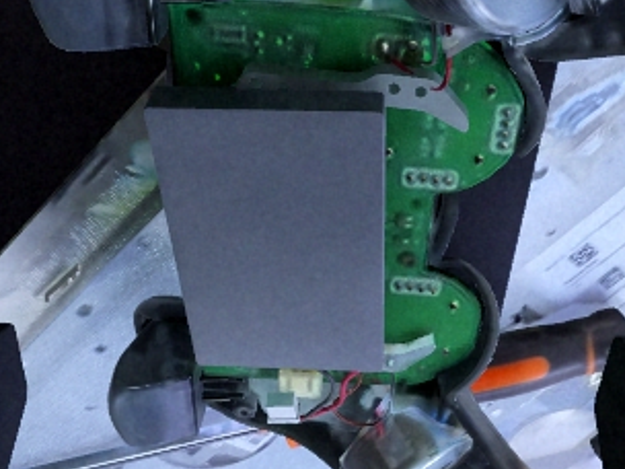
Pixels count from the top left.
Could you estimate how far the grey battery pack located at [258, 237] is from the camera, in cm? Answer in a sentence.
The grey battery pack located at [258, 237] sits about 13.2cm away.
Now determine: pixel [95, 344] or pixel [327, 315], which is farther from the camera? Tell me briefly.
Pixel [95, 344].
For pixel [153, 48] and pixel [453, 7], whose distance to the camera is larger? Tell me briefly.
Pixel [153, 48], by depth.
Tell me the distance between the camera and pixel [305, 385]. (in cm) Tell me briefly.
Estimated at 16.1cm.
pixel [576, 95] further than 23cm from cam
Nope.
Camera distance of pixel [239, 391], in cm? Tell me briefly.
17.2cm, roughly.
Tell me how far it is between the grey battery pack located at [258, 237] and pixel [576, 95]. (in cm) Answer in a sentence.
It comes to 7.8cm.
